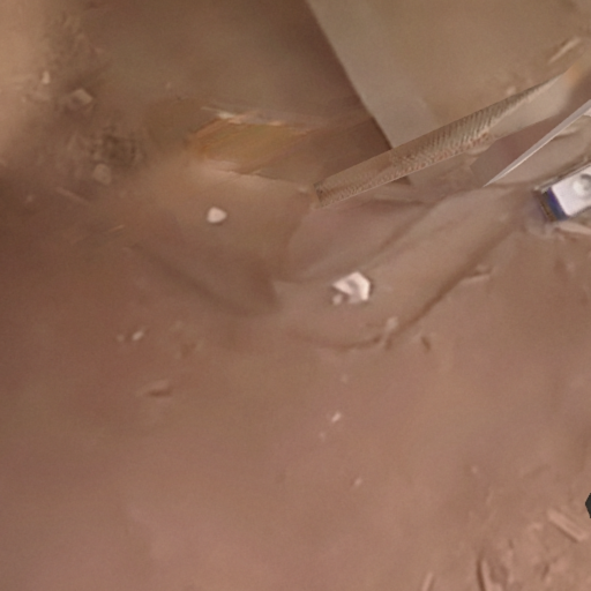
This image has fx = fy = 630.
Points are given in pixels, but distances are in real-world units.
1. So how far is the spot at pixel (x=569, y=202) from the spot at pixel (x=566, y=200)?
7 millimeters.
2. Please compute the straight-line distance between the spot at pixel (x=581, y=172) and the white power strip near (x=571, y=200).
49 millimeters.
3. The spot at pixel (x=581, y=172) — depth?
1016 millimeters.
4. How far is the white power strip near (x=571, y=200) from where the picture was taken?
1012 millimeters.
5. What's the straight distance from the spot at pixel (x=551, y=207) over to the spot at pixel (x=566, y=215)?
34 millimeters.
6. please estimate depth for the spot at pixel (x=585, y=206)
1012 millimeters.
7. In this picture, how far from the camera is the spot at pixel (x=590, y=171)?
1017 millimeters.
